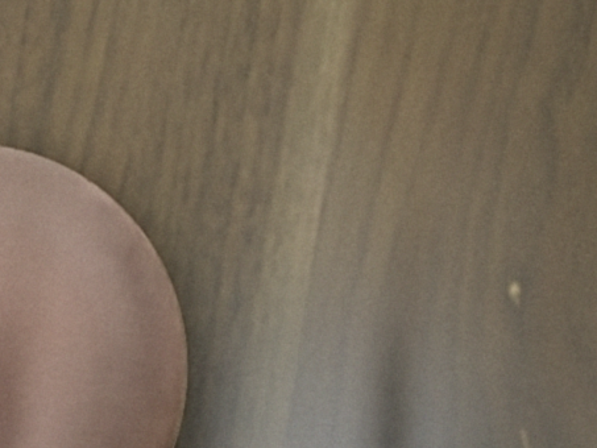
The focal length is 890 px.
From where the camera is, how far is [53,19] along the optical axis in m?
0.213

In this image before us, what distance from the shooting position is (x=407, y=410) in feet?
0.620

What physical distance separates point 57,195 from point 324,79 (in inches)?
2.63

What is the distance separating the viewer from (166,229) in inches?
7.82

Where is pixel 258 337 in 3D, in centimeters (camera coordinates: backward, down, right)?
(-19.2, 2.5, -0.9)

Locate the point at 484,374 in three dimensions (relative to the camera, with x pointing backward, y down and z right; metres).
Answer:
(-0.192, 0.032, 0.039)

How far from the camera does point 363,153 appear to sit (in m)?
0.206

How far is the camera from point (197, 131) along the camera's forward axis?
0.206 m

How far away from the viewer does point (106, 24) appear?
0.699 feet

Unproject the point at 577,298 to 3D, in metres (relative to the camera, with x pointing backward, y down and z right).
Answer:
(-0.198, 0.016, 0.060)

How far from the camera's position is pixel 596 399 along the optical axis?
192mm

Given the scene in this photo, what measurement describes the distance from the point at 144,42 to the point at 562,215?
0.103m

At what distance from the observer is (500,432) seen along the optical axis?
189mm

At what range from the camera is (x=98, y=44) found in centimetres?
21.1
